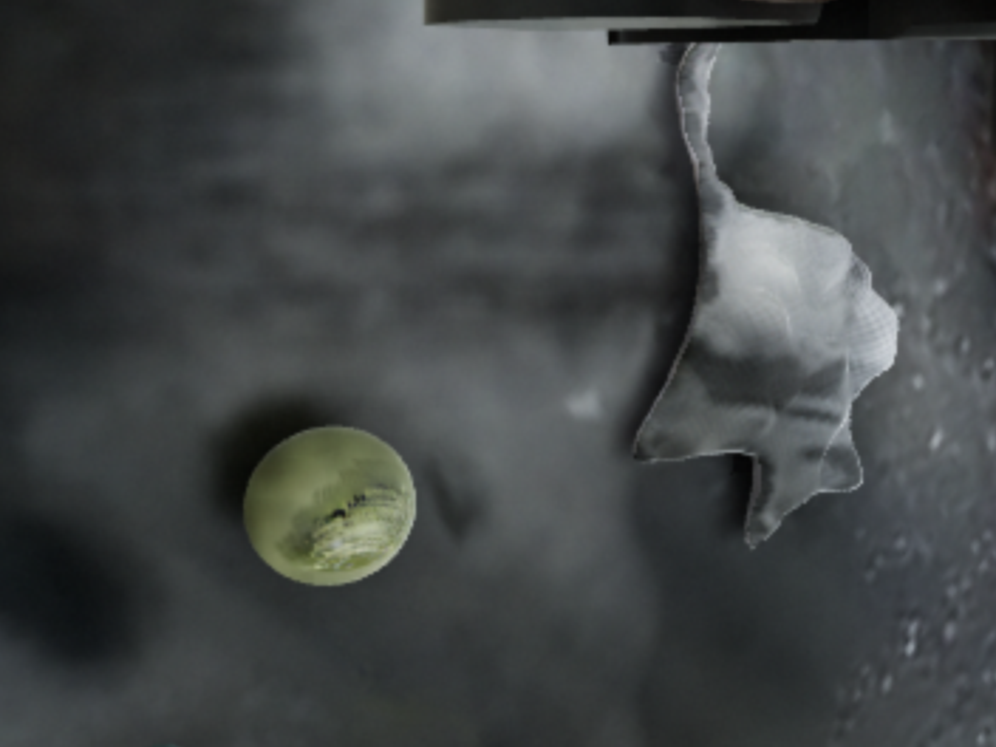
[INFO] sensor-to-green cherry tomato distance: 117 mm
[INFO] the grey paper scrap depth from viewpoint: 153 mm
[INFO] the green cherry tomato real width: 18 mm
